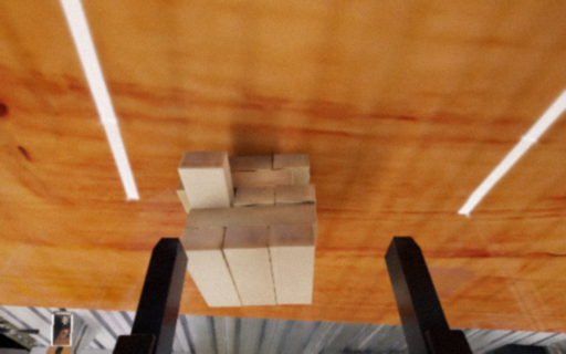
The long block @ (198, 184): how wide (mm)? 28 millimeters
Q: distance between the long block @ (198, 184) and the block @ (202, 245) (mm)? 33 millimeters
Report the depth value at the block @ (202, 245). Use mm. 158 millimeters
